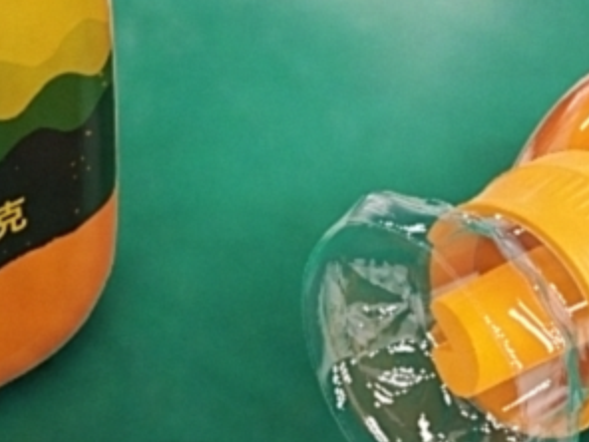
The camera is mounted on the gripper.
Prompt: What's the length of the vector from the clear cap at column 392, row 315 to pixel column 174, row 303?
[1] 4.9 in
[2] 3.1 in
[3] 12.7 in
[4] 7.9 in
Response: [2]

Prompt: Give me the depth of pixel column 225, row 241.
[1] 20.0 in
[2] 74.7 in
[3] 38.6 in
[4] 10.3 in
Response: [4]

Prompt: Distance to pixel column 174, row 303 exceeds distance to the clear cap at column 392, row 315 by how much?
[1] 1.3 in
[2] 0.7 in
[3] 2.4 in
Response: [3]

